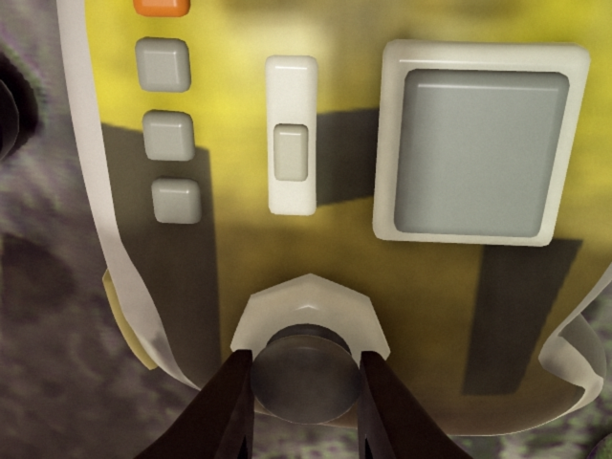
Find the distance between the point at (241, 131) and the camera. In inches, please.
3.9 in
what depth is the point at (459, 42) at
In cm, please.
9.0 cm
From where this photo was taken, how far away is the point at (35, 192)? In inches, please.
5.9 in
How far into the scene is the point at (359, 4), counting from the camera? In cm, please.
9.0 cm
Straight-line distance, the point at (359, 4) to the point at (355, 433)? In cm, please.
13.1 cm
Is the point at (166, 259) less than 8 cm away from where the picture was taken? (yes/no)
no
